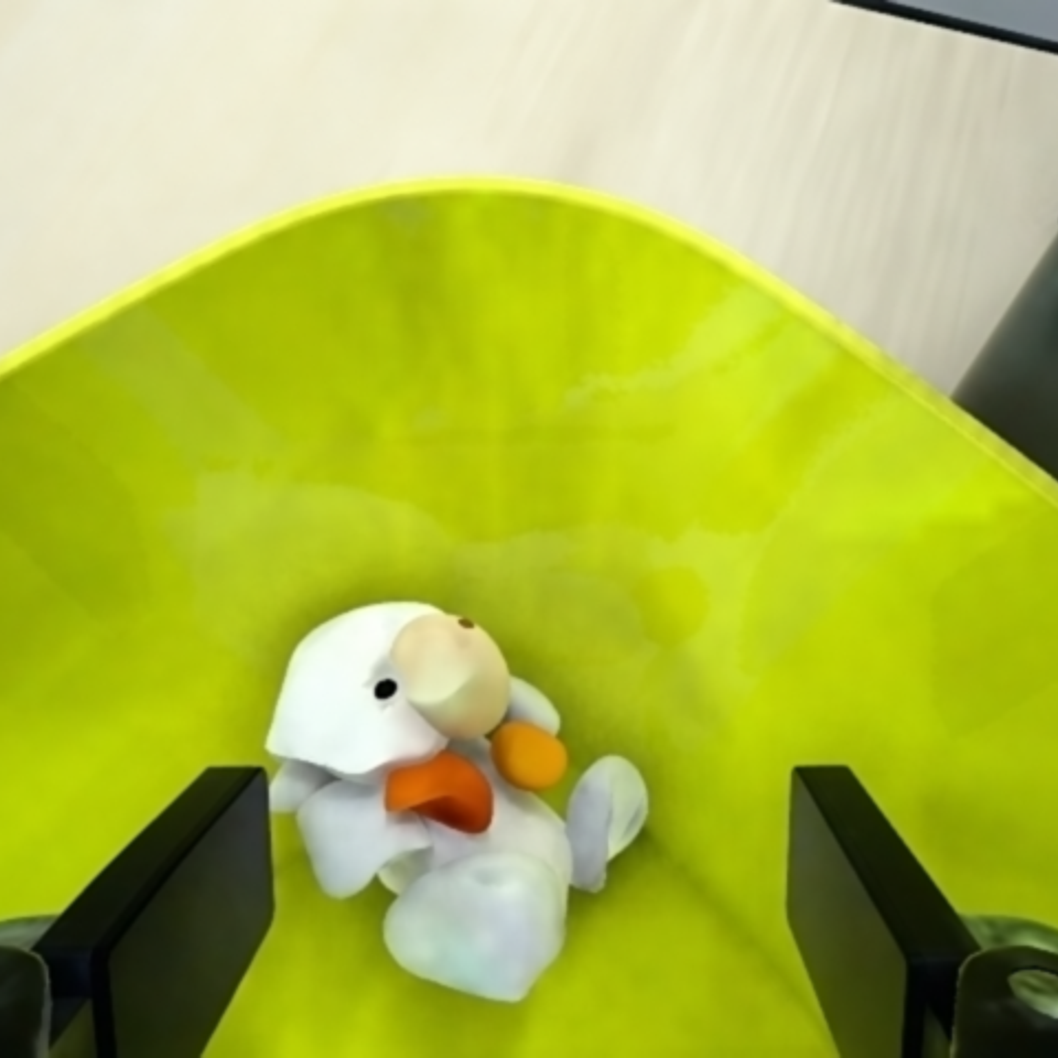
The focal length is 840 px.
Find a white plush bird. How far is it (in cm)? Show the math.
Position in the image: (355, 732)
Edge pixels: (290, 661), (566, 909)
Apparent span = sqrt((566 - 290)^2 + (909 - 661)^2) = 371 px
Actual span: about 4.9 cm
Depth = focal length * actual span / apparent span = 840 * 4.9 / 371 = 11.1 cm
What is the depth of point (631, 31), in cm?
22.5
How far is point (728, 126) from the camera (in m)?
0.213
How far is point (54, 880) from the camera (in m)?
0.125
